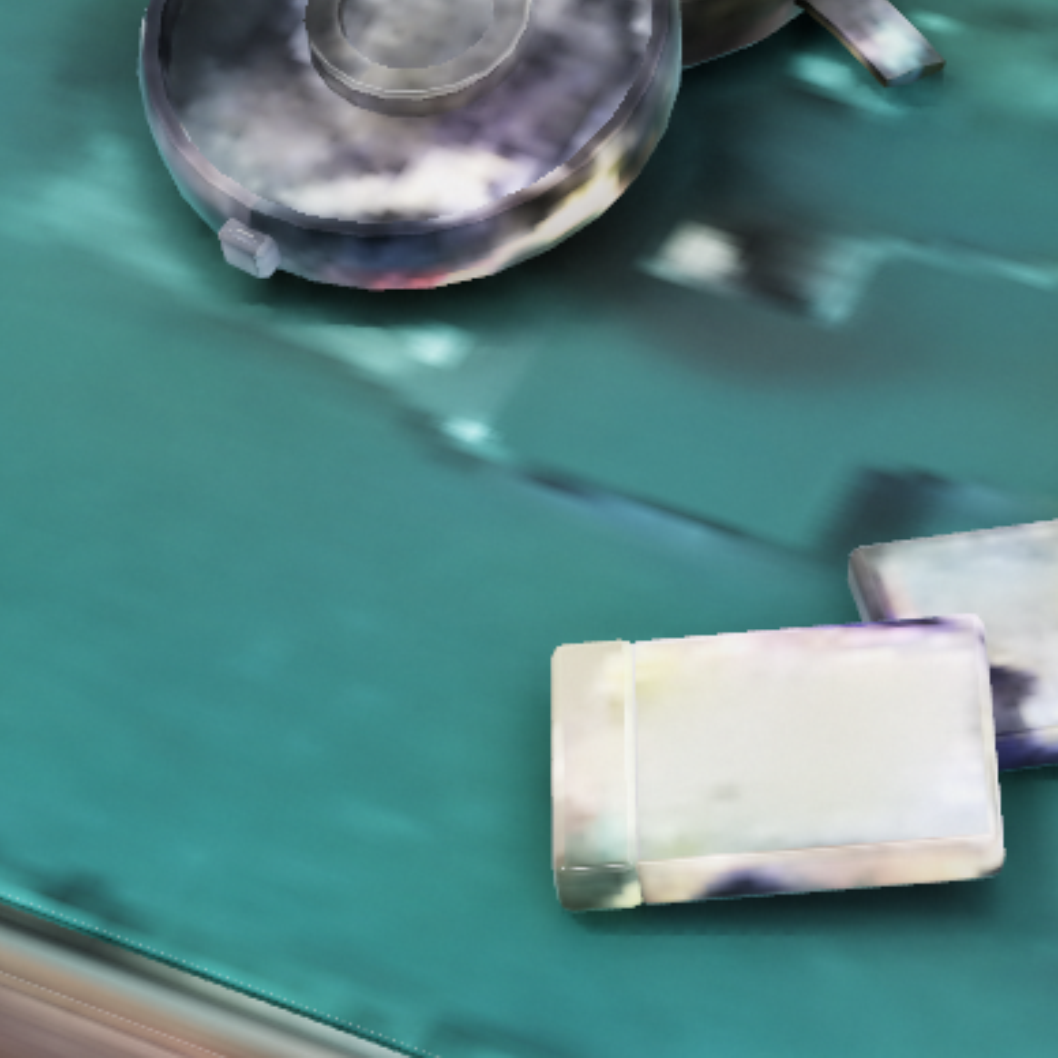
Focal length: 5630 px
The longest measurement of the battery at pixel x=715, y=792 is around 33 mm.
The depth of the battery at pixel x=715, y=792 is 423 mm.
